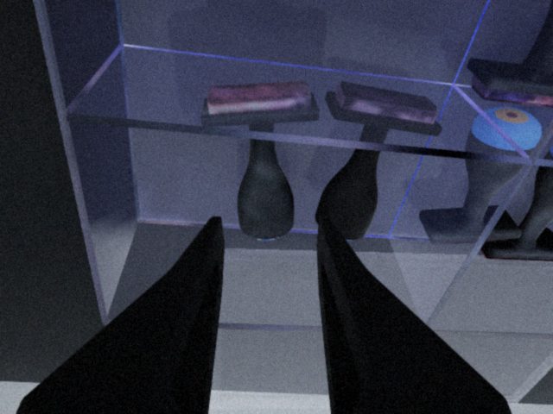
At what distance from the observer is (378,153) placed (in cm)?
14.7

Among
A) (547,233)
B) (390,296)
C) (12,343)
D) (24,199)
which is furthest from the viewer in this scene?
(12,343)

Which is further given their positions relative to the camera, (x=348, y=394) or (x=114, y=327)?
(x=348, y=394)

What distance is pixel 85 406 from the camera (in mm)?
61

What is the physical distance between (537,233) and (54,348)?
26.6cm

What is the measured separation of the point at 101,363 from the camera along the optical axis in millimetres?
69

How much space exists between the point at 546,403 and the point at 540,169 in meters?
0.27

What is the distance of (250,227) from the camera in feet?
0.51

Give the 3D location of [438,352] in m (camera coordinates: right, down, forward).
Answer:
(0.029, 0.026, 0.072)

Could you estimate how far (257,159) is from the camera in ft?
0.47

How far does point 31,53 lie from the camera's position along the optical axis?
13.4 cm

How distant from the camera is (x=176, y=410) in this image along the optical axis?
0.270 feet

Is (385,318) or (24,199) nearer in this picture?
(385,318)

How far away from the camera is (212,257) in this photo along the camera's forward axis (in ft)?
0.37

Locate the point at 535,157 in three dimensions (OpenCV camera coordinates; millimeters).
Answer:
(67, -13, 105)

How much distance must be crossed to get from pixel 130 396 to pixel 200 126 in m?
0.06

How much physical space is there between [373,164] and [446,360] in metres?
0.09
